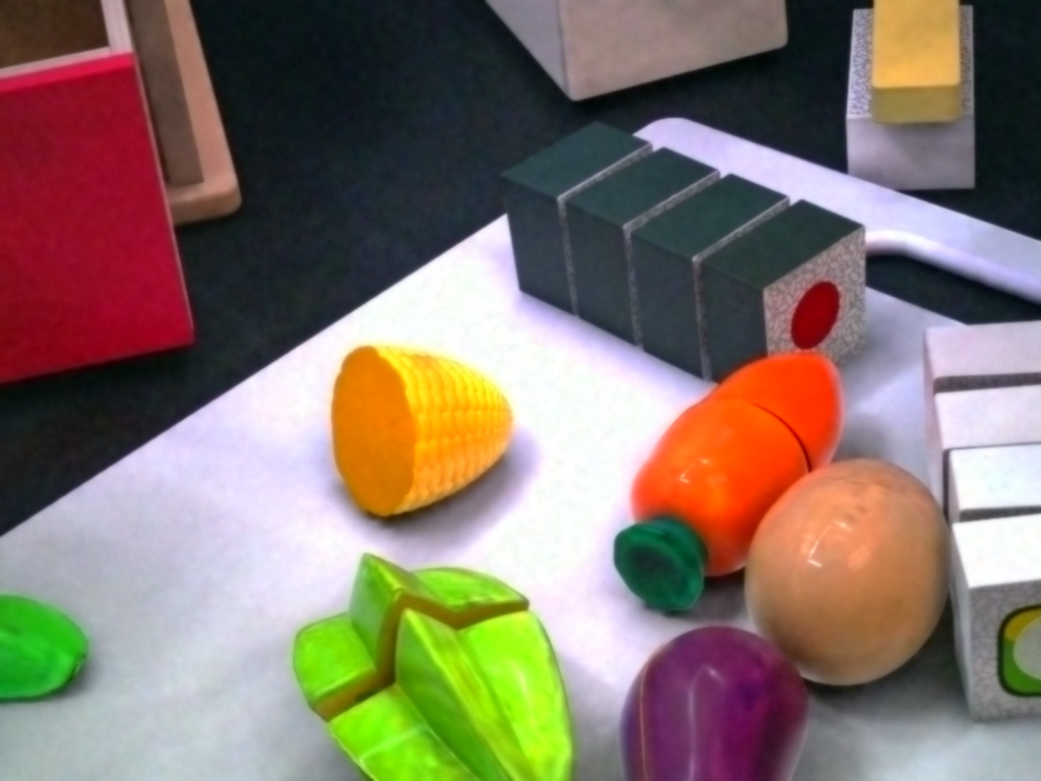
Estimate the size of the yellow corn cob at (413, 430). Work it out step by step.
Real span ≈ 4.4 cm
Edge pixels: (332, 430), (512, 430)
Span in pixels = 512 - 332 = 180 px
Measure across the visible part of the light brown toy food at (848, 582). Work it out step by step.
Real span ≈ 4.2 cm
Edge pixels: (769, 509), (920, 649)
Span in pixels = √((920 - 769)² + (649 - 509)²) = 206 px
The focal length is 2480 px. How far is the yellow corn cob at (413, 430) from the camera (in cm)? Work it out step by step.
Distance = focal length × real span / span in pixels = 2480 × 4.4 / 180 = 60.6 cm
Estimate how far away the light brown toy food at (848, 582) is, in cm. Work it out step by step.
Distance = focal length × real span / span in pixels = 2480 × 4.2 / 206 = 50.6 cm
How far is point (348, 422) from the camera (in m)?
0.598
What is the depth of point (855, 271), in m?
0.616
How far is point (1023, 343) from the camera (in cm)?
56.2
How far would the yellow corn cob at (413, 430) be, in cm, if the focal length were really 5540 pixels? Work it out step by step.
Distance = focal length × real span / span in pixels = 5540 × 4.4 / 180 = 135.4 cm
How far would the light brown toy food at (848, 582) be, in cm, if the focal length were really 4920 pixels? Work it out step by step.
Distance = focal length × real span / span in pixels = 4920 × 4.2 / 206 = 100.3 cm
